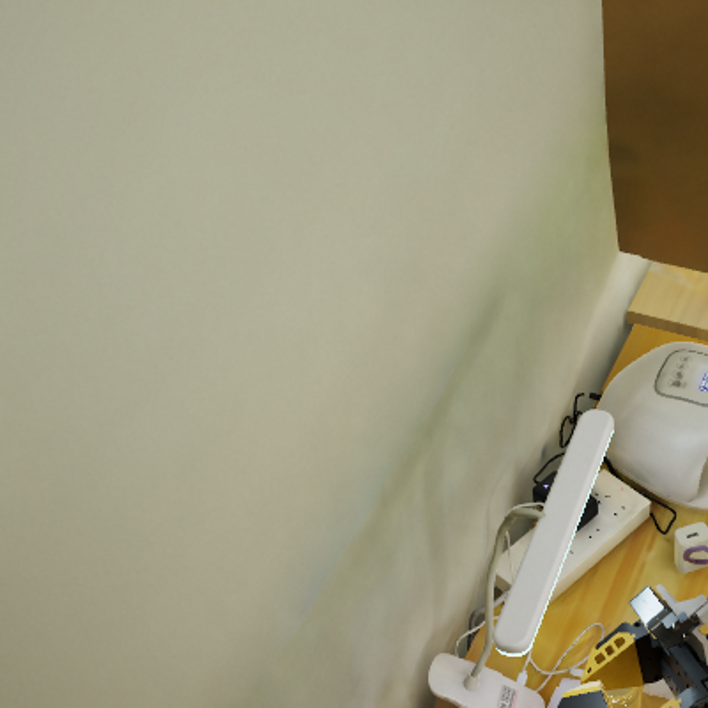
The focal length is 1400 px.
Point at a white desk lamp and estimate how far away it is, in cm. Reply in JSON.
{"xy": [556, 514], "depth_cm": 118.6}
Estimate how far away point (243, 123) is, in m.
0.880
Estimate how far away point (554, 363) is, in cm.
162.0
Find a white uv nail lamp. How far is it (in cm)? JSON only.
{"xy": [682, 461], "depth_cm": 158.6}
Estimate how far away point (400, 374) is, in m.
1.207
